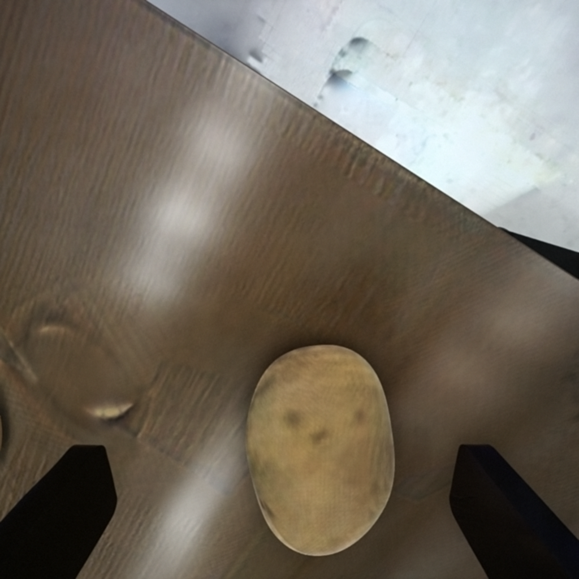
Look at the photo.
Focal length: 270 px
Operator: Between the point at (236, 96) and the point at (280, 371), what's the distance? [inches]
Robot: approx. 2.8 in
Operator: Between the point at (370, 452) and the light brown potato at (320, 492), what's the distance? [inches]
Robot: approx. 0.6 in
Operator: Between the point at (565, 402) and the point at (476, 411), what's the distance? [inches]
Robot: approx. 1.1 in
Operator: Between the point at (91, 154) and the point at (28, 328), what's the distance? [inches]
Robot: approx. 2.3 in
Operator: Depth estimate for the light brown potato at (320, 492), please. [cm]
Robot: approx. 6.3 cm
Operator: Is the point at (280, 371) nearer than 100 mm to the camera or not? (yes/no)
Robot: yes
